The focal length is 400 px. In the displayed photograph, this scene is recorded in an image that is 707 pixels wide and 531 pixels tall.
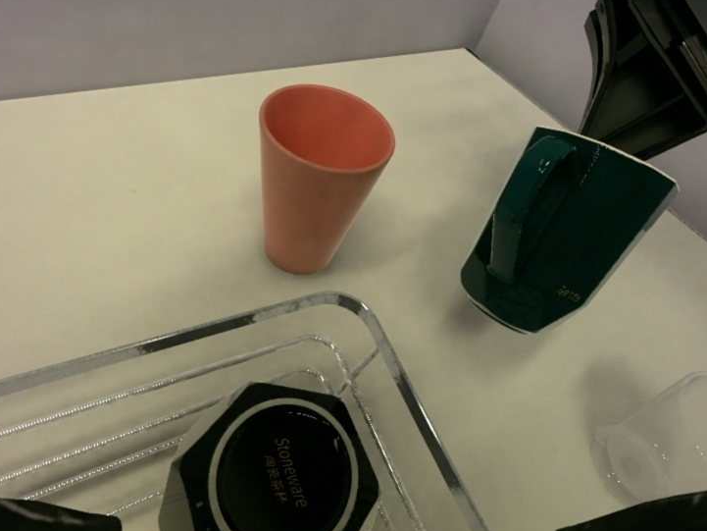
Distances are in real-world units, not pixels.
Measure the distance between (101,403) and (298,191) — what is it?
149mm

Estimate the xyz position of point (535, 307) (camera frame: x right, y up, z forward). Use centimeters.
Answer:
(10.4, -2.4, 23.3)

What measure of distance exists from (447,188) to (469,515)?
1.188 ft

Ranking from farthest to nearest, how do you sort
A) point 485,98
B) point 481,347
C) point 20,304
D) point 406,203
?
1. point 485,98
2. point 406,203
3. point 481,347
4. point 20,304

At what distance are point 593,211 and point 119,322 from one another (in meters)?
0.300

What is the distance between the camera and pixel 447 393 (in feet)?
1.023

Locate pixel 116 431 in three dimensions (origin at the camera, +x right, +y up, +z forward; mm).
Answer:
(-141, -98, 238)

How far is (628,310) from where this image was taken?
0.423m

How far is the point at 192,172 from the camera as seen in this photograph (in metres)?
0.373

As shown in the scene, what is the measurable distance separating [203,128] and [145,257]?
0.170 meters

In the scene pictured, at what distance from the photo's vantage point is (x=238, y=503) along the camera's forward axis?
0.393 feet

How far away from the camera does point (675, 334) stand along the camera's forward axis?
42.1 cm

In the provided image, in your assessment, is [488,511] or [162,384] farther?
[488,511]

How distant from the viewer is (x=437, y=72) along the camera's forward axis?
0.630 m

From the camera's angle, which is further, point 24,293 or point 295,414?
point 24,293

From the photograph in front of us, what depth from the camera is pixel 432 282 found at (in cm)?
37.3

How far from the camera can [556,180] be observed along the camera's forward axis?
0.706 feet

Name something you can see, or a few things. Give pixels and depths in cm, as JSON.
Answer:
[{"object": "pink cup", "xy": [305, 203], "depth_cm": 25.6}, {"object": "clear dish rack", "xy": [457, 491], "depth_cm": 15.9}, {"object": "dark teal mug", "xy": [522, 255], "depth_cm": 22.7}]
